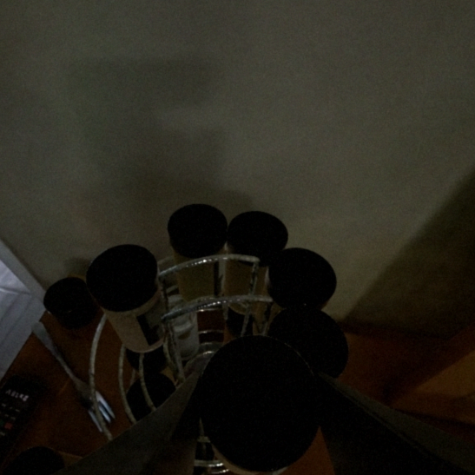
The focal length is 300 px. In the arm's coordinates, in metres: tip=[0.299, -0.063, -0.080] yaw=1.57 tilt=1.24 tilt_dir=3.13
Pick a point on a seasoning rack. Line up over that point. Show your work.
Seasoning rack: at (207, 352)
Where the gripper would land: (252, 383)
Error right in the image ≈ -0.024 m
Error up in the image ≈ 0.088 m
Image right, in the arm's axes = (cos(yaw), sin(yaw)) = (cos(1.57), sin(1.57)) = (0.001, 1.000)
Image up, in the arm's axes = (-sin(yaw), cos(yaw)) = (-1.000, 0.001)
Move = error right × image right + error up × image up = -0.024 × (0.001, 1.000) + 0.088 × (-1.000, 0.001) = (-0.088, -0.024) m
Target = tip + move = (0.299, -0.063) + (-0.088, -0.024) = (0.211, -0.087) m
Length of the move = √((-0.088)² + (-0.024)²) = 0.091 m
Lined up before the move (within 0.02 m)? 0.091 ≥ 0.02, so no
